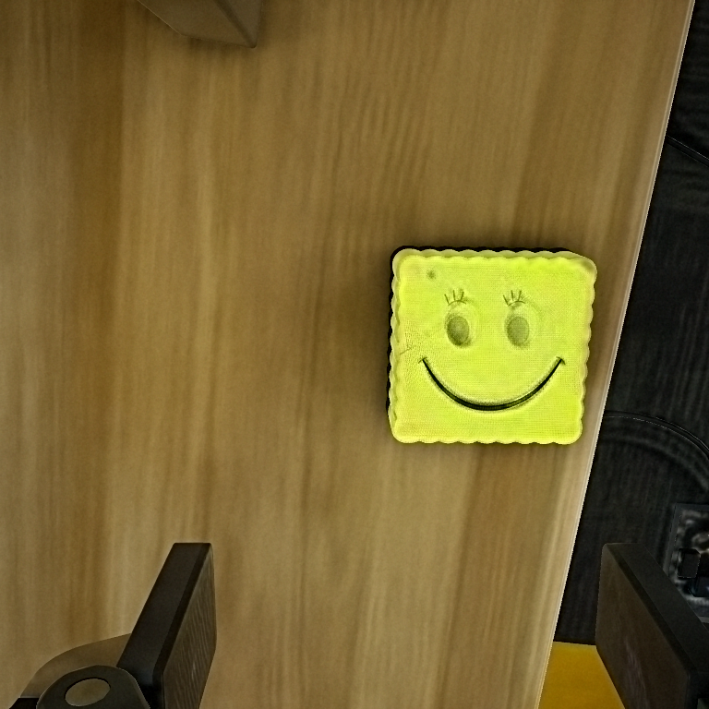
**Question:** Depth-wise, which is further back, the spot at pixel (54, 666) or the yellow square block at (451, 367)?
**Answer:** yellow square block at (451, 367)

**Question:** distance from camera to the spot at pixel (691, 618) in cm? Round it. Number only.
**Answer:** 11

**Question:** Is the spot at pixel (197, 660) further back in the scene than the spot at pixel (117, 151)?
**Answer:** Nope

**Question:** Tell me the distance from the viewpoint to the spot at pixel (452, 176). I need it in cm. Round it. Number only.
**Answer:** 21

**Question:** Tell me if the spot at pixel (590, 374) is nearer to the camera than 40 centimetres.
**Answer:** Yep

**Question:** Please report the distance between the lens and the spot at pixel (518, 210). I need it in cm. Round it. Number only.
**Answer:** 21

